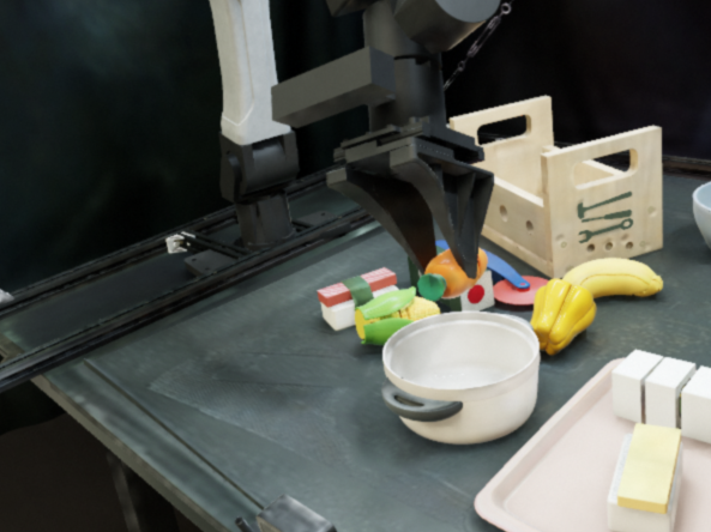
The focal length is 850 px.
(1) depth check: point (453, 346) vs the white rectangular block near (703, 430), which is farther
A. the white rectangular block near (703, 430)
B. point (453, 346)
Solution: B
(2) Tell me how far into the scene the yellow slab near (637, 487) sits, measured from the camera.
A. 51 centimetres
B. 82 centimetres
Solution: A
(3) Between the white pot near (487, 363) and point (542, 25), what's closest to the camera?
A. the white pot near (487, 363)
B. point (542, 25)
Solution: A
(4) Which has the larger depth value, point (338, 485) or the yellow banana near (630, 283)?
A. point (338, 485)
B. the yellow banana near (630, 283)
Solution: B
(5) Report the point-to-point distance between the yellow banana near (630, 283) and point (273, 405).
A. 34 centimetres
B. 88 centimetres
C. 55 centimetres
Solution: A
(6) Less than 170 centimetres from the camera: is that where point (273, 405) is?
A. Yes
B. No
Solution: A
